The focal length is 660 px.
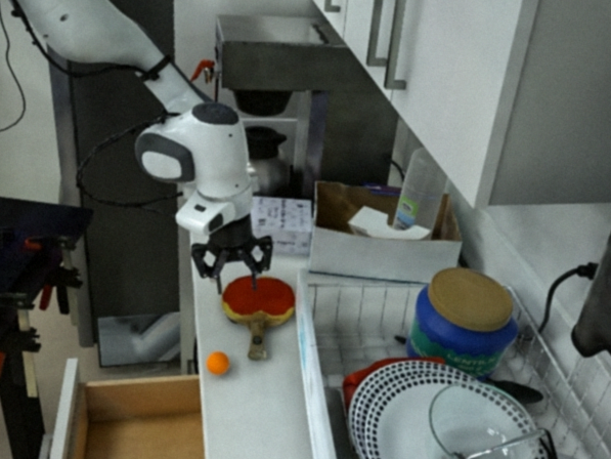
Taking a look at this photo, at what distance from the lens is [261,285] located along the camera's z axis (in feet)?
4.55

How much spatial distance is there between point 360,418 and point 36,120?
2167mm

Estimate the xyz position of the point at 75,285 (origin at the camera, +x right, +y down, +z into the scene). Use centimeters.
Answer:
(-51.1, 12.4, 147.7)

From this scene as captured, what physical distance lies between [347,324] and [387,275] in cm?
17.9

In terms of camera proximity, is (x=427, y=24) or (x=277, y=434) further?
(x=277, y=434)

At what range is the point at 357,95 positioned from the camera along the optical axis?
1.50 metres

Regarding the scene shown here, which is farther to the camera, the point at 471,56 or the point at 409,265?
the point at 409,265

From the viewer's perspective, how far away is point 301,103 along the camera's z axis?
163.4 cm

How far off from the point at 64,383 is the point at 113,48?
59.2 cm

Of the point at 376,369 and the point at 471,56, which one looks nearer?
the point at 471,56

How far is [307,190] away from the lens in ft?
5.37

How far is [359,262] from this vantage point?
142.2 centimetres

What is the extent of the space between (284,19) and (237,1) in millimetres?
136

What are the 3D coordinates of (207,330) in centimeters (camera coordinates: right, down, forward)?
(-18.8, 19.3, 127.1)

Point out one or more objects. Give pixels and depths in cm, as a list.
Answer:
- red paddle (280, 301): 134.3 cm

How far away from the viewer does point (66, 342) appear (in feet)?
8.01

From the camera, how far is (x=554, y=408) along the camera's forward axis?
1.17 meters

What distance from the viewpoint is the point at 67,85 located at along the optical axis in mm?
1738
